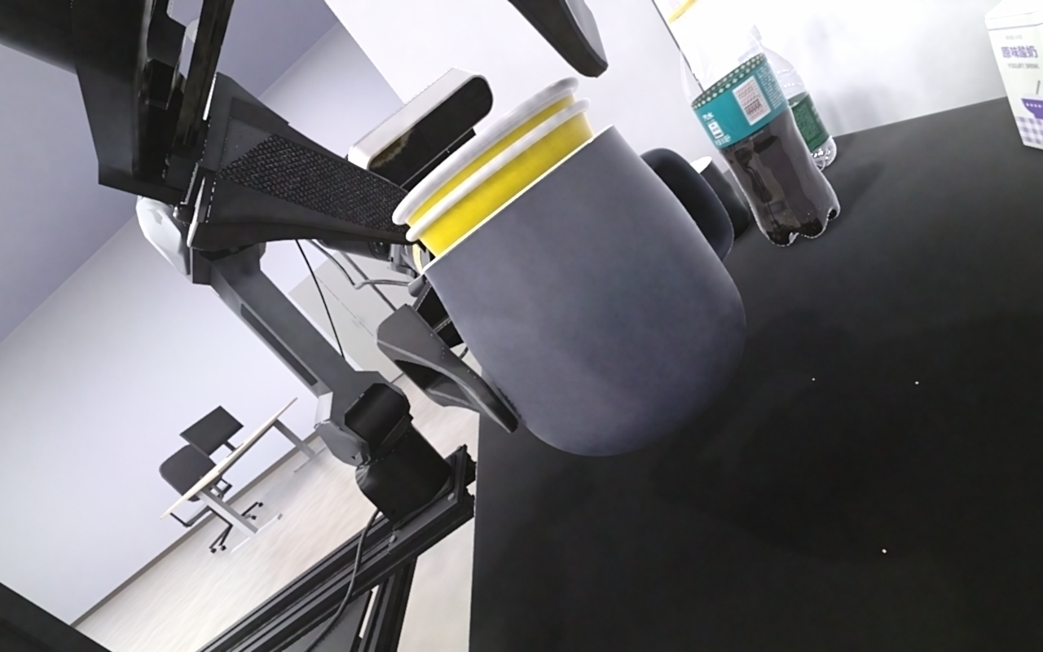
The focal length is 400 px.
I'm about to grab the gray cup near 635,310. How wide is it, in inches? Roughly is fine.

About 3 inches, judging by the image.

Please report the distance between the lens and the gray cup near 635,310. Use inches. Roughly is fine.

It's roughly 4 inches from the lens.

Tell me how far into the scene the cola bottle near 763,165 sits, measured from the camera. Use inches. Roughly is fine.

14 inches or so.

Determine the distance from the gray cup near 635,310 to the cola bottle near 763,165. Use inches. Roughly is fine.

That's roughly 13 inches.

